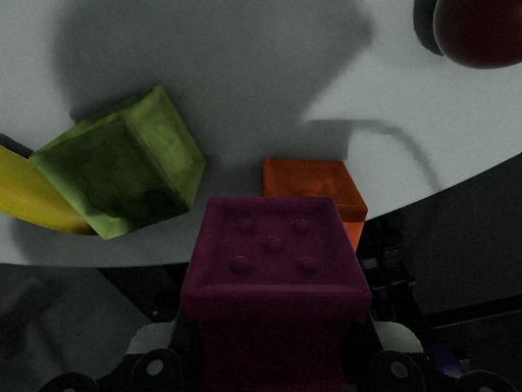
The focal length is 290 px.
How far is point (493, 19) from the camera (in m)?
0.11
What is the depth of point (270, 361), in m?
0.10
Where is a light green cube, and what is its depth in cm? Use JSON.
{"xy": [145, 162], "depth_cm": 13.3}
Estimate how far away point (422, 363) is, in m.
0.08
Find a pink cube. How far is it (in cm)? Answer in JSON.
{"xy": [297, 270], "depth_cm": 9.3}
